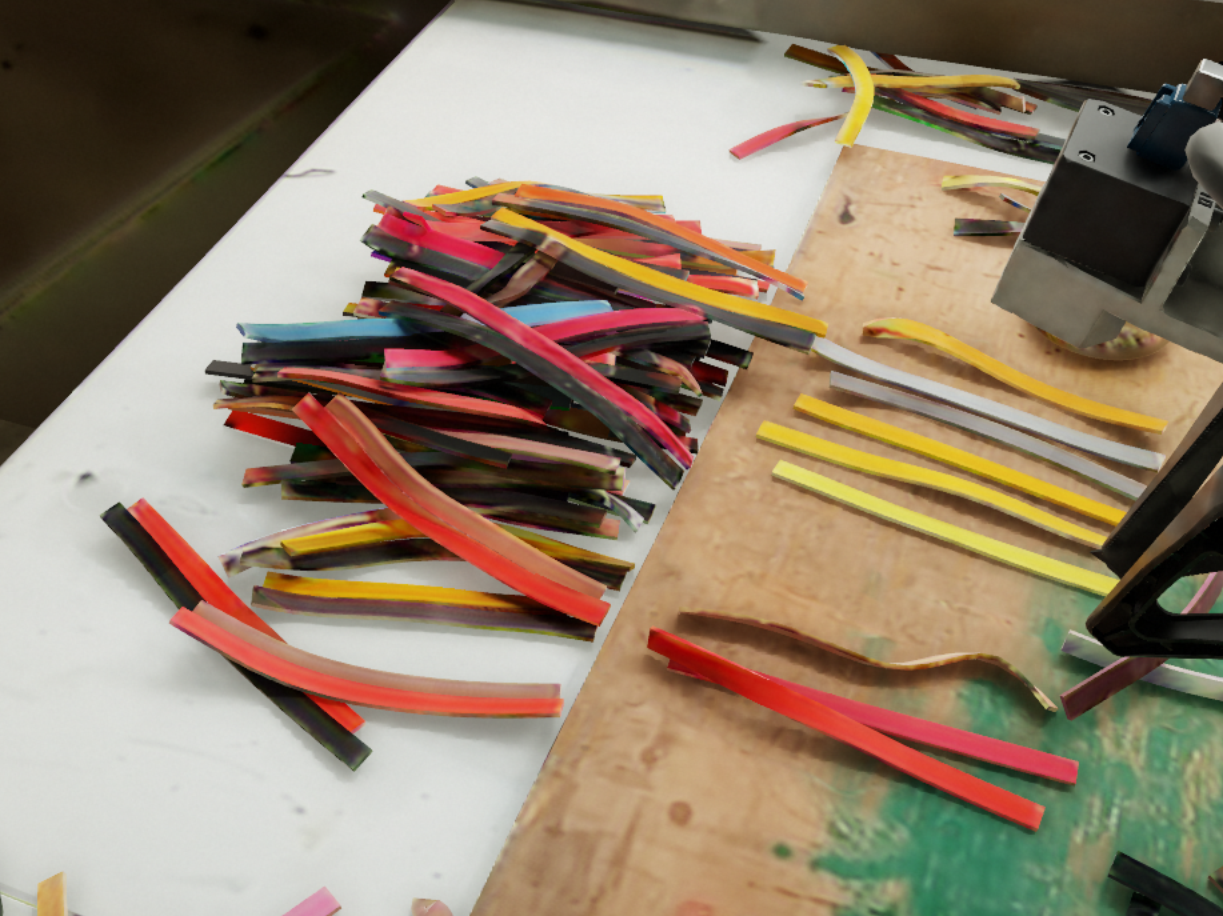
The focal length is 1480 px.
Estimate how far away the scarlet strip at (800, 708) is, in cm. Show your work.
Real size ≈ 13.8 cm
Edges: (648, 638), (1040, 820)
Apparent size = sqrt((1040 - 648)^2 + (820 - 638)^2) = 432 px
Distance from the camera = focal length * real size / apparent size = 1480 * 13.8 / 432 = 47.3 cm
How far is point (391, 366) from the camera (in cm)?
56.6
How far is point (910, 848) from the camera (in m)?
0.460
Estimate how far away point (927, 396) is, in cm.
60.8
